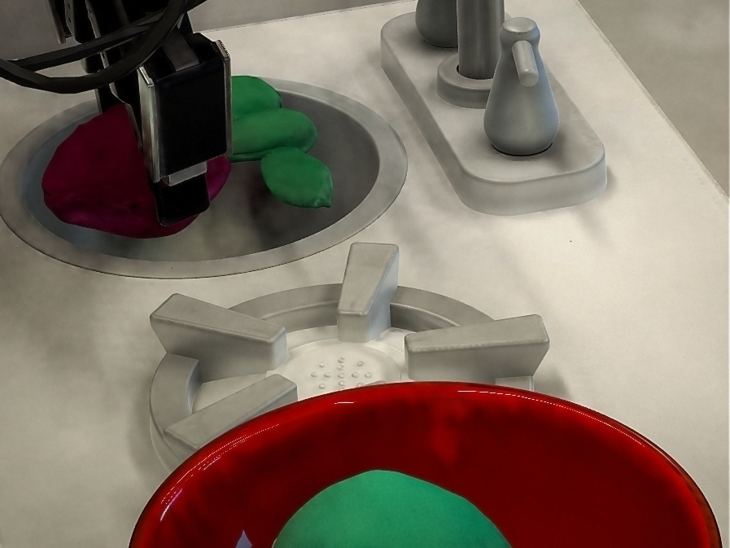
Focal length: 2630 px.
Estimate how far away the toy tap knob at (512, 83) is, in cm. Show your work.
Physical size ≈ 5.1 cm
Endpoints: (500, 30), (529, 156)
Apparent size = √((529 − 500)² + (156 − 30)²) = 129 px
Depth = focal length × physical size ÷ apparent size = 2630 × 5.1 ÷ 129 = 104.0 cm
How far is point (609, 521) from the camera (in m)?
0.749
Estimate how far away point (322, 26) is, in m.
1.167
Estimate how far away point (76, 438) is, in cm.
89.7
